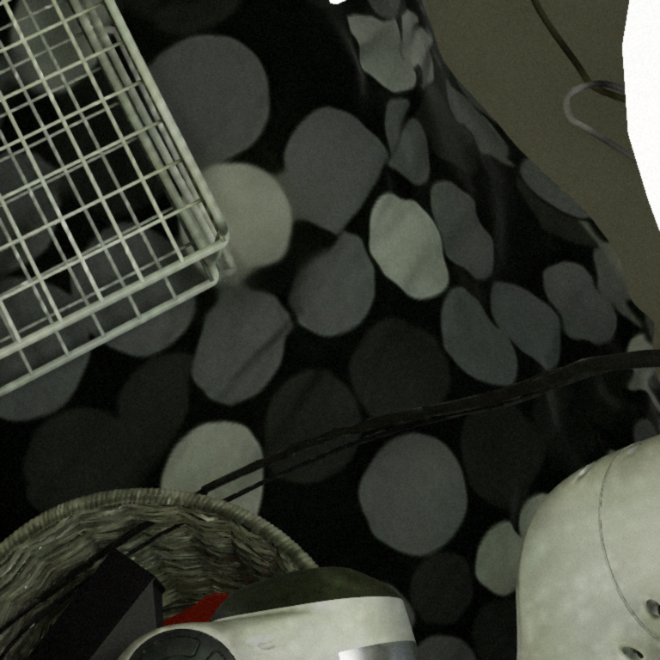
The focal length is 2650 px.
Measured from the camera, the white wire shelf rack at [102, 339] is 1.75 metres away.
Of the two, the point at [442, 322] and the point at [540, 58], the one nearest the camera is the point at [442, 322].
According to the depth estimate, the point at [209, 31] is 1.95 metres from the camera.
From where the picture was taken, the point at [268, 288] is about 1.90 metres away.
